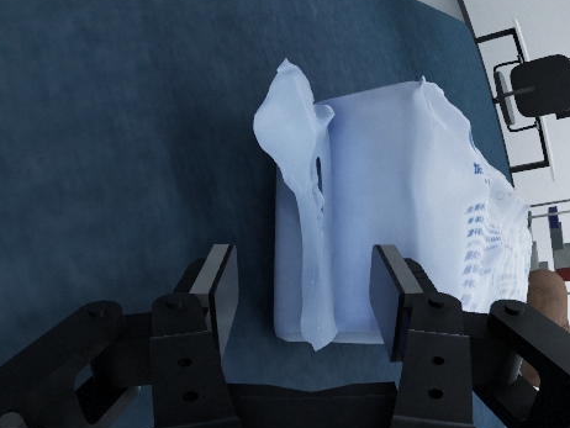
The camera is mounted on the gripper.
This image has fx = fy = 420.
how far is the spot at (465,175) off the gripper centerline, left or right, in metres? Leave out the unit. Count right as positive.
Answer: +0.067
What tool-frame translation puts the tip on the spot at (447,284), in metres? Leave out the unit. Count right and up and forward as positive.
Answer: (+0.054, -0.010, +0.011)
